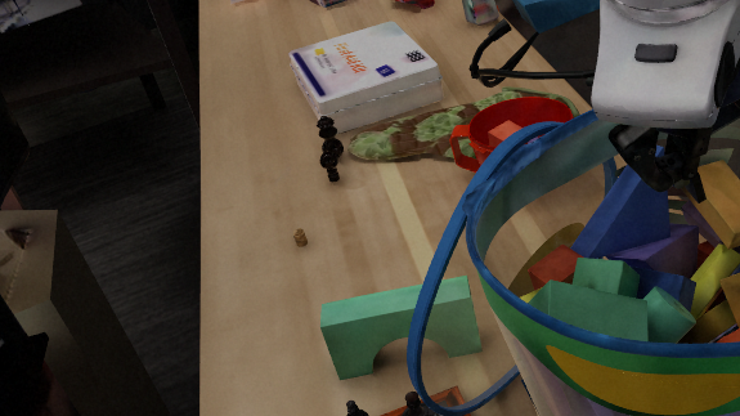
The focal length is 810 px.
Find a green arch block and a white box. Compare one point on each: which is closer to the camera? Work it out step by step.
Green arch block: pixel (357, 338), depth ≈ 80.6 cm
White box: pixel (339, 71), depth ≈ 132.6 cm
Compare the depths: 80.6 < 132.6
Answer: green arch block
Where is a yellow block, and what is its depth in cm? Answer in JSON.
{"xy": [722, 211], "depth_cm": 63.6}
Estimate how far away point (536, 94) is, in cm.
124.7
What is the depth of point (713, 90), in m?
0.398
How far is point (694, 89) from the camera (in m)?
0.398
